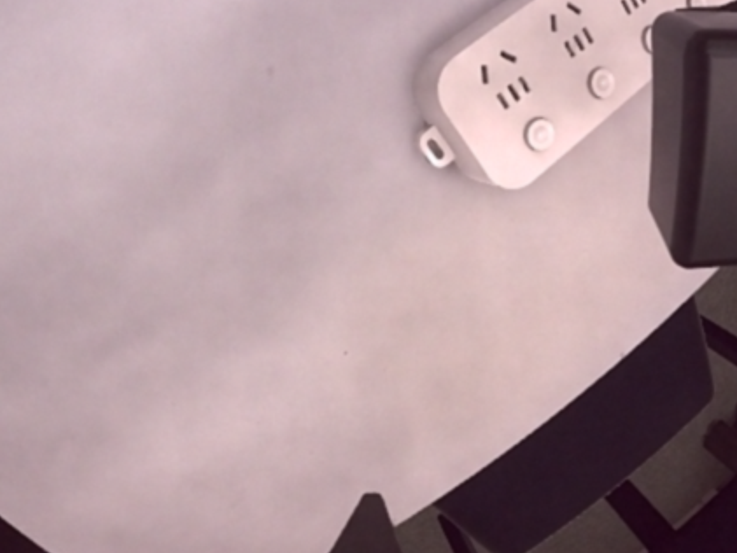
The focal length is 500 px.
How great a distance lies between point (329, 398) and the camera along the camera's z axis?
269mm

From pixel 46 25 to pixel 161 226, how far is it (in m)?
0.11

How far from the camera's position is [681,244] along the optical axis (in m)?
0.07

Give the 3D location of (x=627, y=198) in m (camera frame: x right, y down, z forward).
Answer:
(0.152, -0.045, 0.266)

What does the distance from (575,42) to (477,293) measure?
138mm

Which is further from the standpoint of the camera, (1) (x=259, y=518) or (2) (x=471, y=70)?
(1) (x=259, y=518)

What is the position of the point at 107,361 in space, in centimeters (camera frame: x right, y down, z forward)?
(-13.4, 4.4, 23.2)

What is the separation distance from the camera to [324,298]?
0.808 ft

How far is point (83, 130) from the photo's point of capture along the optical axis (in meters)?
0.19

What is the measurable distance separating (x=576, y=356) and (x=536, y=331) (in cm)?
4.2

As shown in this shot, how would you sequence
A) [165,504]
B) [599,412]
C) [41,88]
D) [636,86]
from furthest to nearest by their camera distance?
[599,412]
[165,504]
[636,86]
[41,88]

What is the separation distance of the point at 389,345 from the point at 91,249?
0.16 metres

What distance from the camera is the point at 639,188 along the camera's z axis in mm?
265

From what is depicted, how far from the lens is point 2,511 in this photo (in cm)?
25.1

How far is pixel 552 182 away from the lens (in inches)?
9.88

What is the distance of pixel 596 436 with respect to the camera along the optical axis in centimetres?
66.3

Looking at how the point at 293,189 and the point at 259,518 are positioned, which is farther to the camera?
the point at 259,518
